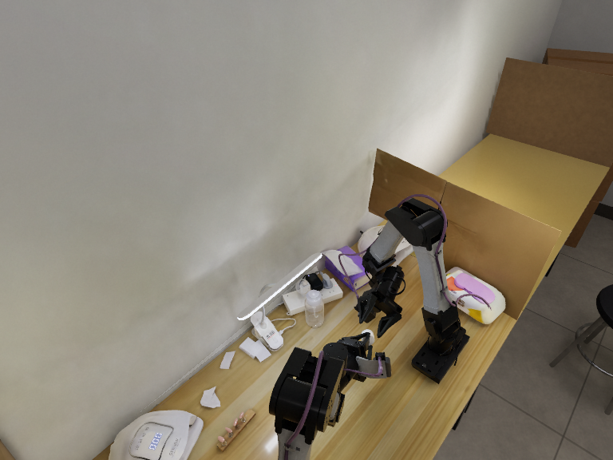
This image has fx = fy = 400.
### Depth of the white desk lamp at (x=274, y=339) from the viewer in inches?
It's roughly 46.5 inches from the lens.

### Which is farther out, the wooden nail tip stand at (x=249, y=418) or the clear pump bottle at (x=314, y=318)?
The clear pump bottle is deeper.

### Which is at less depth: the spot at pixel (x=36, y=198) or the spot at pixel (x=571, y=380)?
That's the spot at pixel (x=36, y=198).

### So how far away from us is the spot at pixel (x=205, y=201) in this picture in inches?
I'd estimate 35.4 inches.

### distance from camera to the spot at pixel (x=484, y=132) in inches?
90.8 inches from the camera.

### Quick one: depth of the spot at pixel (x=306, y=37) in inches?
It's 36.7 inches away.

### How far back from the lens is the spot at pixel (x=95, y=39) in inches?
Close to 23.7 inches.

